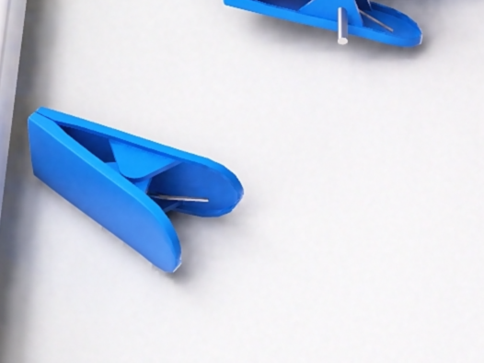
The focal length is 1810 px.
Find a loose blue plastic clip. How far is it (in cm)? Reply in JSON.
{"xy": [136, 168], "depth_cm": 45.4}
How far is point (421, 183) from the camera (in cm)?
47.3
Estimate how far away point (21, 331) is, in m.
0.44
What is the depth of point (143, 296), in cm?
44.6
